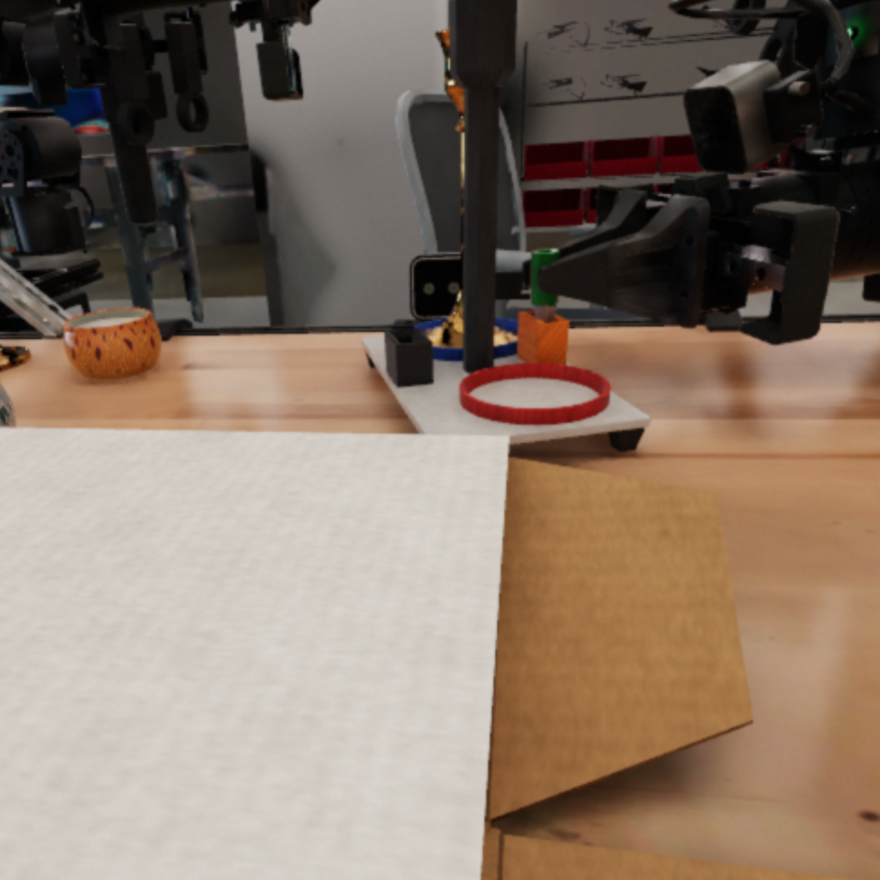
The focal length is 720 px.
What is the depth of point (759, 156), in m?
0.338
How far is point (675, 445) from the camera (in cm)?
32.9
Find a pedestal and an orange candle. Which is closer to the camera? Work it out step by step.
Pedestal: at (530, 398), depth ≈ 34.3 cm
Orange candle: at (93, 354), depth ≈ 46.0 cm
Comparison: 34.3 < 46.0
Closer: pedestal
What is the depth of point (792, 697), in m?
0.186
